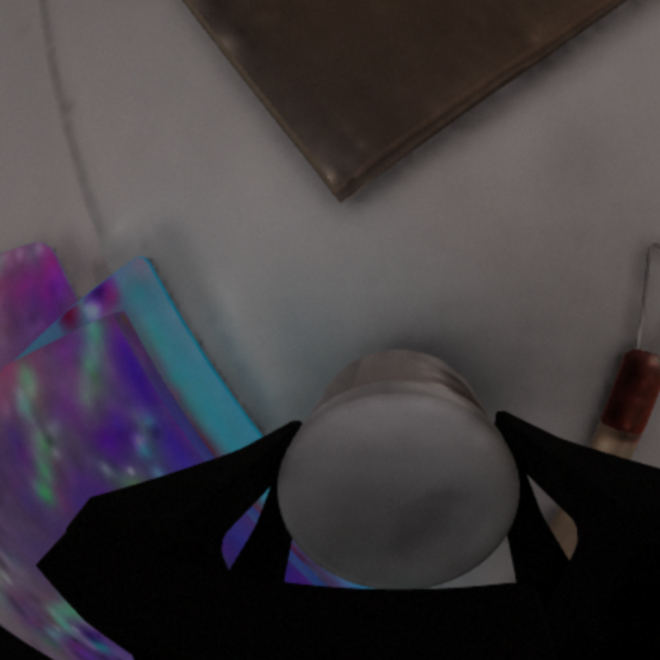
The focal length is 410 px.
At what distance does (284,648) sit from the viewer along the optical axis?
40 millimetres

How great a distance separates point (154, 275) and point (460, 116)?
152 mm

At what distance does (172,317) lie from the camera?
7.14 inches

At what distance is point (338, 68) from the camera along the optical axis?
0.426ft

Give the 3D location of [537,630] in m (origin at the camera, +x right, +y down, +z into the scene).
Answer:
(0.021, 0.036, 0.035)

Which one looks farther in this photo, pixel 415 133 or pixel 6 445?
pixel 6 445

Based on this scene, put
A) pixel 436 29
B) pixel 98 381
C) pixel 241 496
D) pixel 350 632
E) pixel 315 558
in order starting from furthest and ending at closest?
pixel 98 381
pixel 436 29
pixel 315 558
pixel 241 496
pixel 350 632

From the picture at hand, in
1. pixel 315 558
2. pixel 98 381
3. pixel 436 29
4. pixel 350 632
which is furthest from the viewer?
pixel 98 381

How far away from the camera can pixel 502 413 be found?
112 millimetres

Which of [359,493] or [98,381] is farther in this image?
[98,381]

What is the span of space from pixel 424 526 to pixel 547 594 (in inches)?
1.44

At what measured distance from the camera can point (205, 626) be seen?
0.138ft

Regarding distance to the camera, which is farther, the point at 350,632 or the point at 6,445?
the point at 6,445

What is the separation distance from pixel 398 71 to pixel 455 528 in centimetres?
14.8

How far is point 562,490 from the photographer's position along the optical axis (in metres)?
0.066

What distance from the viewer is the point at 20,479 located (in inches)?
7.78

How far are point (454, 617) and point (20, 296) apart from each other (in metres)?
0.258

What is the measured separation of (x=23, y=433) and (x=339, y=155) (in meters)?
0.228

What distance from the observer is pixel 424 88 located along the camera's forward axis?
127 millimetres

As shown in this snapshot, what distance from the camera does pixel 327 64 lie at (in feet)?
0.427

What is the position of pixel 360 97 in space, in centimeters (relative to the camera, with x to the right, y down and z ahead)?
(0.9, -8.3, 13.1)

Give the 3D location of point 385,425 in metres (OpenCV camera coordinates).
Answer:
(0.012, 0.022, 0.091)
